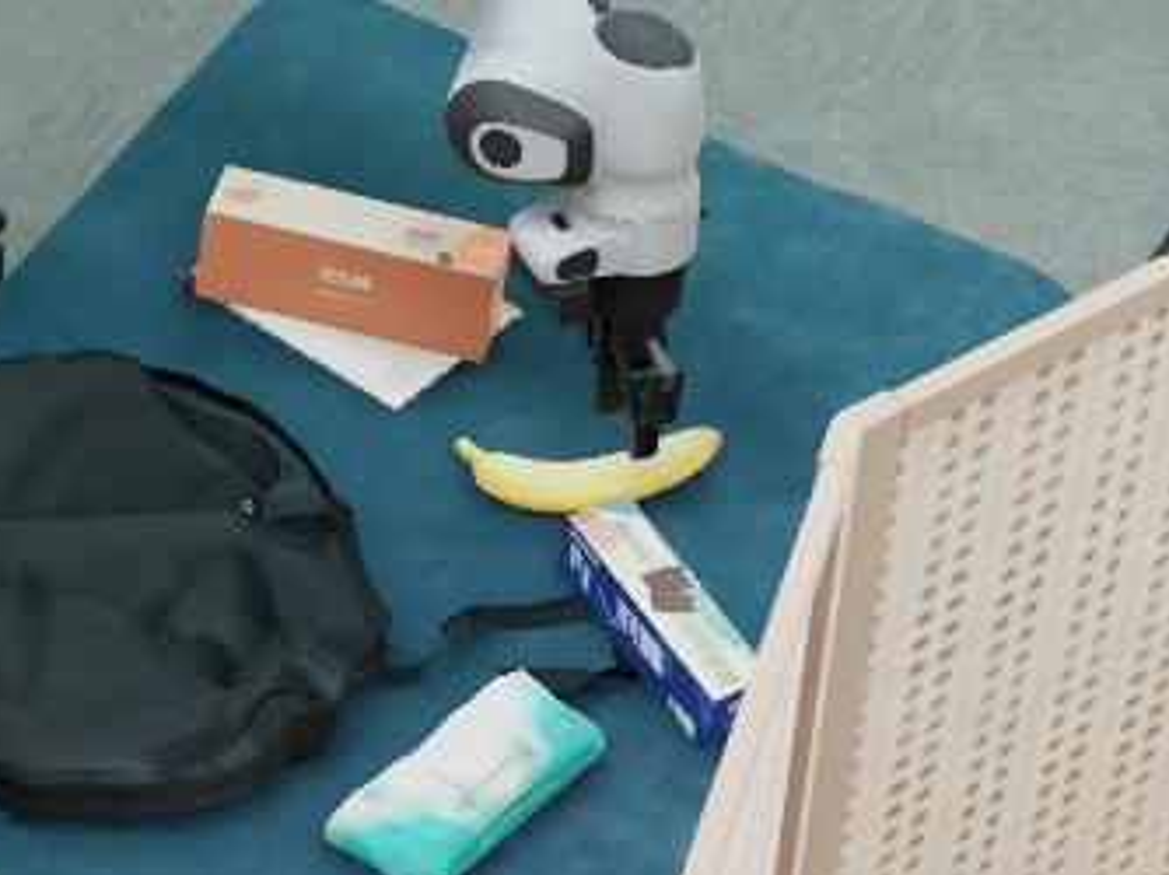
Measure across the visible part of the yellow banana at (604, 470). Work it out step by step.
Real span ≈ 16.6 cm
Edges: (476, 476), (699, 466)
Span in pixels = √((699 − 476)² + (476 − 466)²) = 223 px
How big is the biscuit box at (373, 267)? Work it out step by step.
Real span ≈ 23.0 cm
Edges: (203, 227), (500, 298)
Span in pixels = √((500 − 203)² + (298 − 227)²) = 305 px
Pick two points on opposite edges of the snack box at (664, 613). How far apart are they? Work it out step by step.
Real span ≈ 7.4 cm
Edges: (620, 649), (699, 586)
Span in pixels = √((699 − 620)² + (649 − 586)²) = 101 px
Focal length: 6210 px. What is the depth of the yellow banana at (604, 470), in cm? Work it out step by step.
Depth = focal length × real span / span in pixels = 6210 × 16.6 / 223 = 462.3 cm
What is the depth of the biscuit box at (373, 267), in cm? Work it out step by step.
Depth = focal length × real span / span in pixels = 6210 × 23.0 / 305 = 468.3 cm
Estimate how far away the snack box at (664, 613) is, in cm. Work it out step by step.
Depth = focal length × real span / span in pixels = 6210 × 7.4 / 101 = 455.0 cm
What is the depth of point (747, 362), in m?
4.694
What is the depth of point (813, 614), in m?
3.248
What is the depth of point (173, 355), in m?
4.638
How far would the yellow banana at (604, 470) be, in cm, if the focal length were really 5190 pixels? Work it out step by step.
Depth = focal length × real span / span in pixels = 5190 × 16.6 / 223 = 386.3 cm
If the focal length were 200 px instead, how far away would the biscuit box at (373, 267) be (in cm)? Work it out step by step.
Depth = focal length × real span / span in pixels = 200 × 23.0 / 305 = 15.1 cm
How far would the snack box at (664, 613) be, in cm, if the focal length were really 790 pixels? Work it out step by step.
Depth = focal length × real span / span in pixels = 790 × 7.4 / 101 = 57.9 cm
